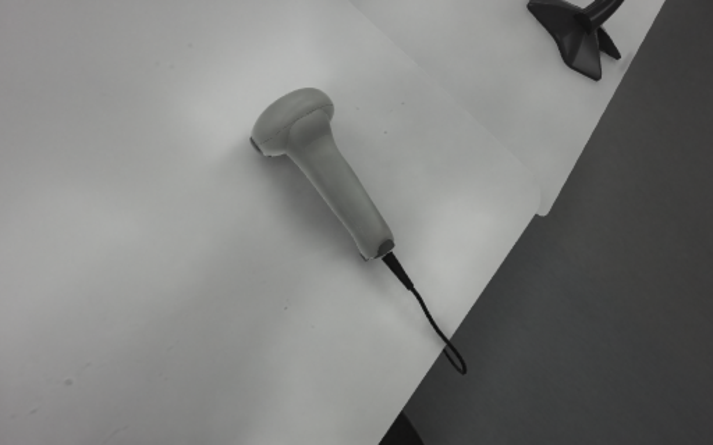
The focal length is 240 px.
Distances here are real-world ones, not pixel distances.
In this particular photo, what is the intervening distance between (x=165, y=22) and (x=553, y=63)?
54.6 centimetres

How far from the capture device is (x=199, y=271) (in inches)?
7.93

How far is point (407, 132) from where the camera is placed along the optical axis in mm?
265

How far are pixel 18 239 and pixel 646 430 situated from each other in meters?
2.003

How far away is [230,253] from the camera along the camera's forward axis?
20.8 cm

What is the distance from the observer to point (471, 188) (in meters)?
0.266

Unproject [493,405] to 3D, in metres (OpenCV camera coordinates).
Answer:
(0.553, 0.738, 0.967)

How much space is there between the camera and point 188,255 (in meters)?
0.203

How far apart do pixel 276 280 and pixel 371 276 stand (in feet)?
0.281

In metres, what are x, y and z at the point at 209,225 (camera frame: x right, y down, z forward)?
(-0.129, 0.003, 0.210)

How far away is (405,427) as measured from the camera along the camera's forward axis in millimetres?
637

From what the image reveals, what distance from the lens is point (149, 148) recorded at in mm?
214

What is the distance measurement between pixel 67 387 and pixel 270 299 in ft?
0.482

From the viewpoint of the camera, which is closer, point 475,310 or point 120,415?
point 120,415

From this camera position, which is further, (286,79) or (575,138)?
(575,138)

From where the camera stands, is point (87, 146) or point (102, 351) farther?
point (87, 146)

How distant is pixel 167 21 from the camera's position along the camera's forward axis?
0.241m
